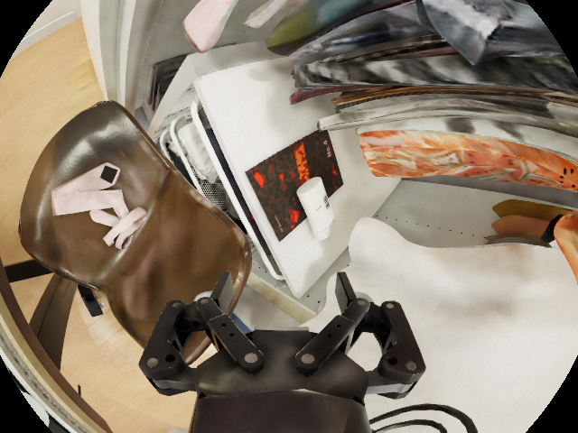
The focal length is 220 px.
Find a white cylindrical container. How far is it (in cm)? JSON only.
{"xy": [322, 221], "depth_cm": 41.0}
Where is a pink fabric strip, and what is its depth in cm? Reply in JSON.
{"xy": [65, 200], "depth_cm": 38.7}
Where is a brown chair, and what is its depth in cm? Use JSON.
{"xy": [130, 276], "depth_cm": 50.6}
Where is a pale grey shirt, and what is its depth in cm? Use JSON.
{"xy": [461, 105], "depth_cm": 15.8}
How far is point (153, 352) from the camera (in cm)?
8.2
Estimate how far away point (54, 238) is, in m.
0.371
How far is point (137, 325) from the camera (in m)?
0.393
